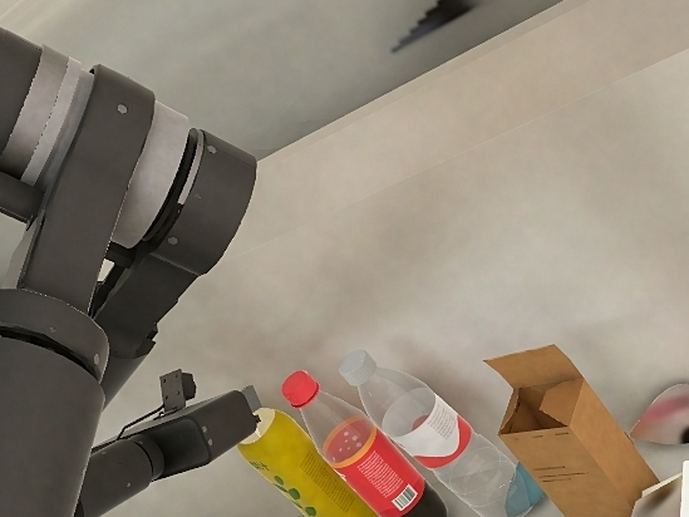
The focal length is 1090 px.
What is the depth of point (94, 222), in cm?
54.1
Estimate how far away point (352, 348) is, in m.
1.03
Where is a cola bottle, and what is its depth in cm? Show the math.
Position in the image: (348, 447)
Edge pixels: (348, 484), (392, 443)
Apparent span = √((392 − 348)² + (484 − 443)²) = 60 px
True span ≈ 5.7 cm
Depth = focal length × true span ÷ apparent span = 1090 × 5.7 ÷ 60 = 103.5 cm
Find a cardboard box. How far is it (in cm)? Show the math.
Position in the image: (545, 387)
Edge pixels: (527, 471), (608, 410)
Apparent span = √((608 − 527)² + (471 − 410)²) = 101 px
True span ≈ 8.2 cm
Depth = focal length × true span ÷ apparent span = 1090 × 8.2 ÷ 101 = 88.5 cm
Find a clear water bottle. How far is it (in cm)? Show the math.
Position in the image: (402, 394)
Edge pixels: (427, 467), (466, 421)
Apparent span = √((466 − 427)² + (467 − 421)²) = 60 px
True span ≈ 5.6 cm
Depth = focal length × true span ÷ apparent span = 1090 × 5.6 ÷ 60 = 101.7 cm
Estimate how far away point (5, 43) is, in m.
0.54
